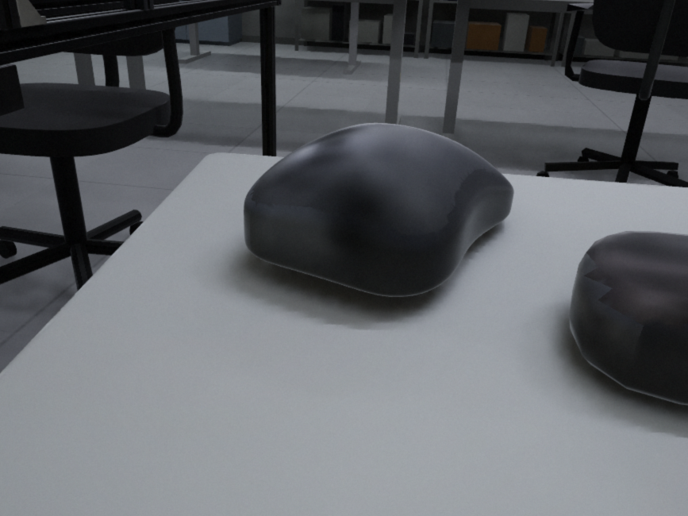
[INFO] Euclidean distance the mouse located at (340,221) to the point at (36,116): 1.319 m
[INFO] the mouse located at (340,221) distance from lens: 0.148 m
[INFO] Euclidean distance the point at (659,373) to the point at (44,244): 1.688 m
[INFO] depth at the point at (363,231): 0.146 m
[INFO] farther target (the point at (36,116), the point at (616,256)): the point at (36,116)
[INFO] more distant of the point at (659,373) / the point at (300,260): the point at (300,260)
